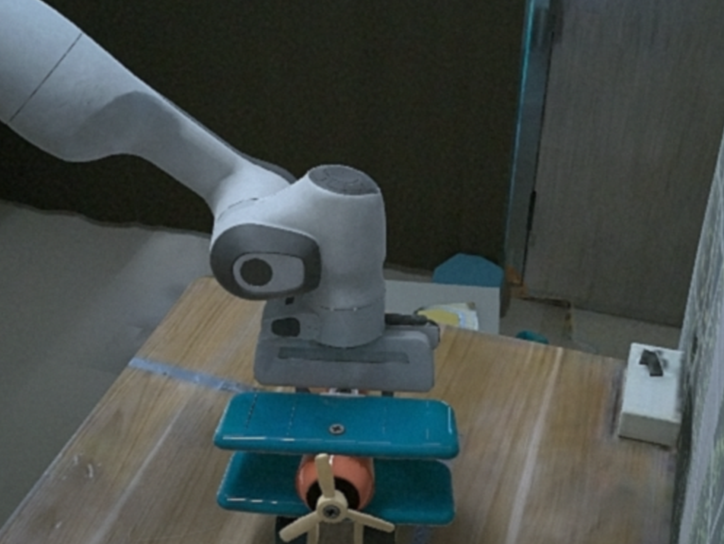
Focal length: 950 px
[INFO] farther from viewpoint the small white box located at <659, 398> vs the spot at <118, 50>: the spot at <118, 50>
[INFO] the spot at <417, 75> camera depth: 2.52 m
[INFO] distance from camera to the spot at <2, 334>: 2.72 m
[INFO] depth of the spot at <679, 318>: 2.76 m
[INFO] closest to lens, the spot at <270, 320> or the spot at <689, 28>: the spot at <270, 320>
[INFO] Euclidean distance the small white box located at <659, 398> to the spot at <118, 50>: 2.04 m
